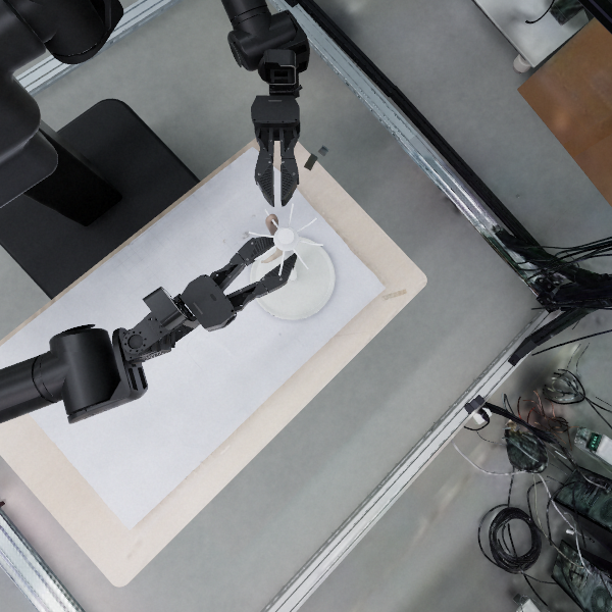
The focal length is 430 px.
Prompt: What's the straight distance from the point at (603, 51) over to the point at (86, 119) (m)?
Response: 1.88 metres.

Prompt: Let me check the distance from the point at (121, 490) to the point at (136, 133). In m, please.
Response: 1.06 metres.

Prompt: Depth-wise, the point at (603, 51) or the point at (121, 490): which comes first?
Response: The point at (121, 490).

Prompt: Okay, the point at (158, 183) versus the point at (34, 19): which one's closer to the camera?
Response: The point at (34, 19).

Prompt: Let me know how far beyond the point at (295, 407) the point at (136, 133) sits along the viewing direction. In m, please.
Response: 0.34 metres.

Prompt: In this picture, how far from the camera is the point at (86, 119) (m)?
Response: 1.42 metres.

